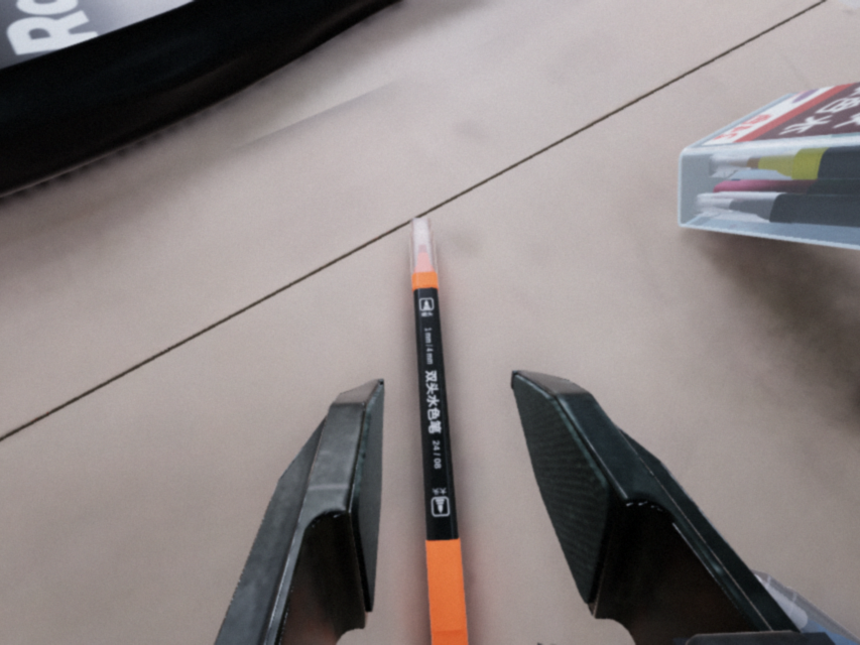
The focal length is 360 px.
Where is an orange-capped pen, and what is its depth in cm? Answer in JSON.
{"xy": [433, 415], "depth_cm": 12.0}
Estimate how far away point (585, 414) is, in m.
0.066
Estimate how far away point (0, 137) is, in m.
0.147
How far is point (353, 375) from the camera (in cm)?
13.9
